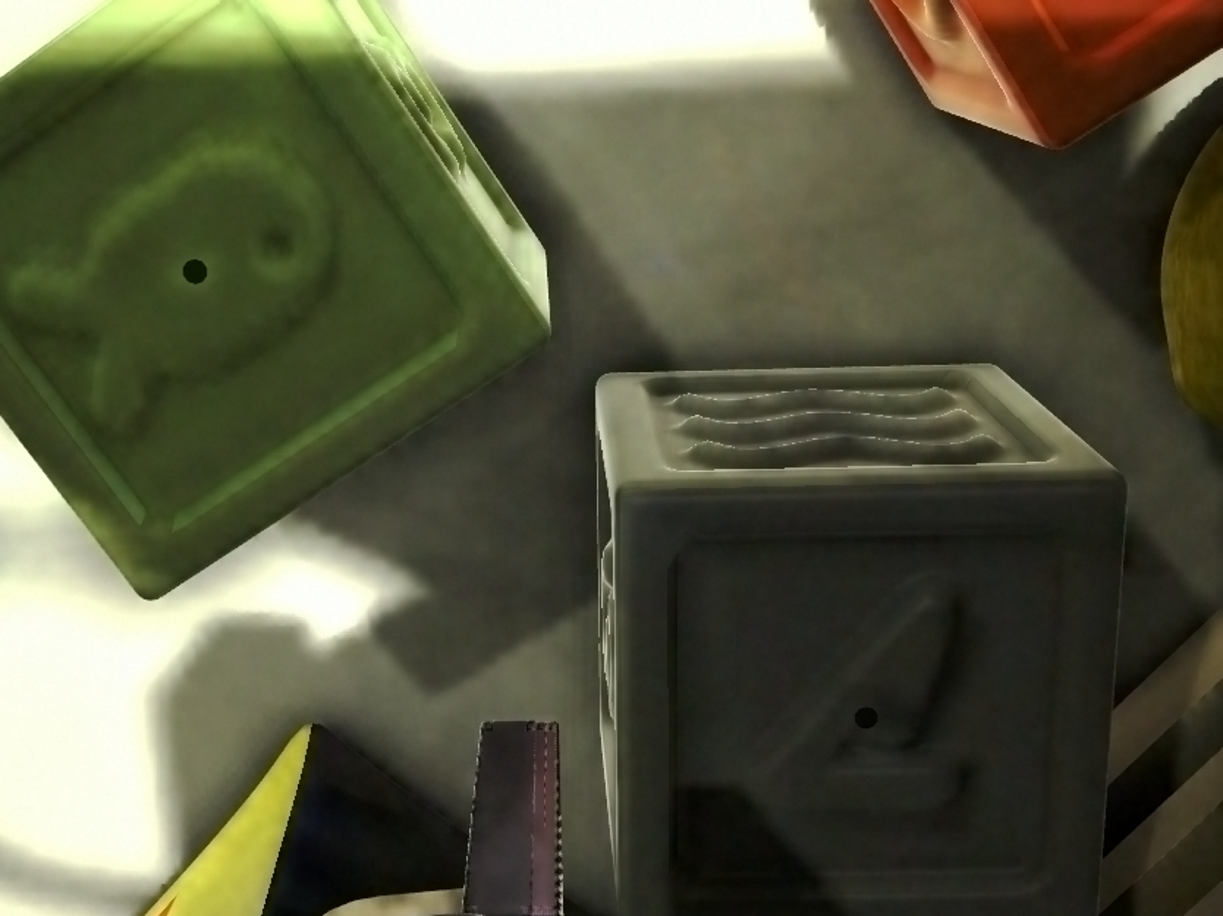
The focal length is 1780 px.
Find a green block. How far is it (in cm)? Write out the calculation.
Location: (266, 257)
Opposite edges: (62, 32), (355, 470)
Size in the image = sqrt((355 - 62)**2 + (470 - 32)**2) = 527 px
Actual size ~ 5.3 cm
Depth = focal length * actual size / size in the image = 1780 * 5.3 / 527 = 17.9 cm
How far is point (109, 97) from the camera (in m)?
0.18
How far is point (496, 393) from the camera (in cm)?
24.2
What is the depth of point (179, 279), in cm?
18.4
